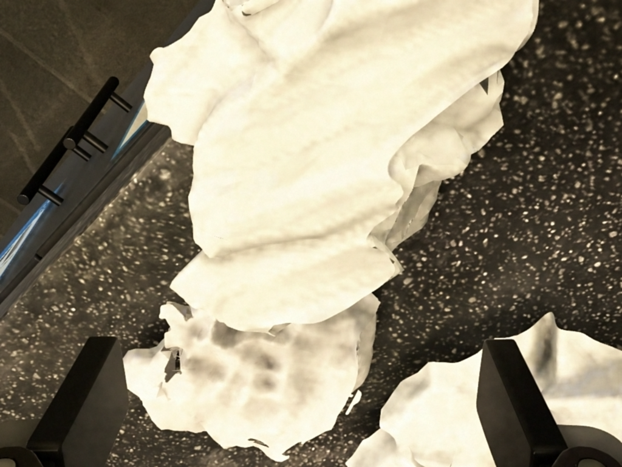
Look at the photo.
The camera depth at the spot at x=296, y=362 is 29.8 centimetres.
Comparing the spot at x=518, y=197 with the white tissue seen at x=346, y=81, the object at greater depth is the spot at x=518, y=197.
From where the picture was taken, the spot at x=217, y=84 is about 20.7 centimetres away.
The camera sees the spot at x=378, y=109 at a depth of 20.0 centimetres.
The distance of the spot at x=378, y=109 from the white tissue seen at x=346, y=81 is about 1.3 centimetres.
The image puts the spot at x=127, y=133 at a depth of 52.6 centimetres.
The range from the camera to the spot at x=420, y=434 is 29.5 centimetres.
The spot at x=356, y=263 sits 20.9 centimetres from the camera.
